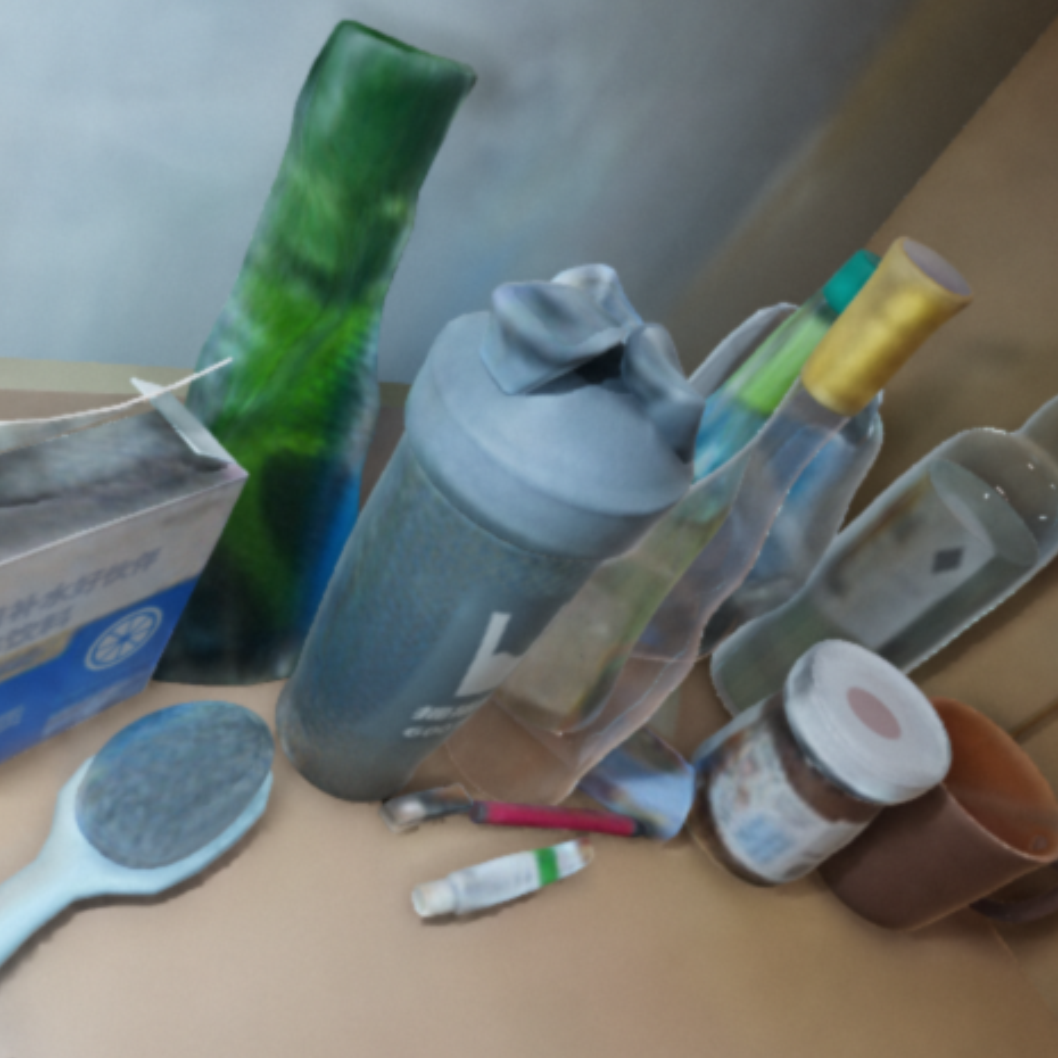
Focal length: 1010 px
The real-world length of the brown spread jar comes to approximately 13.2 centimetres.
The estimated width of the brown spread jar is 7.7 centimetres.
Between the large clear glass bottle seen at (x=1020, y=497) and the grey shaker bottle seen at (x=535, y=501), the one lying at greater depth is the large clear glass bottle.
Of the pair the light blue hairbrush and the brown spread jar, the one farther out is the brown spread jar.
